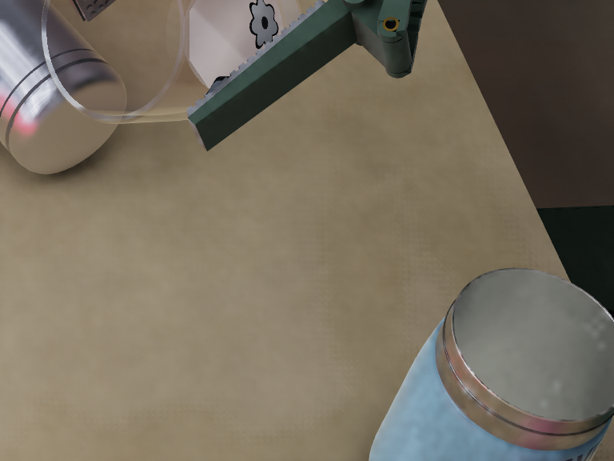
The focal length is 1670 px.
<question>Say whether pixel (287, 193) sits closer to the lens than pixel (573, 26) does. Answer yes or no.</question>
<answer>yes</answer>
<question>Could you figure out which of pixel (459, 422) and pixel (229, 307) is farther away?</question>
<answer>pixel (229, 307)</answer>
<question>I'd like the distance from the camera to pixel (412, 10).</question>
<answer>64.6 centimetres</answer>
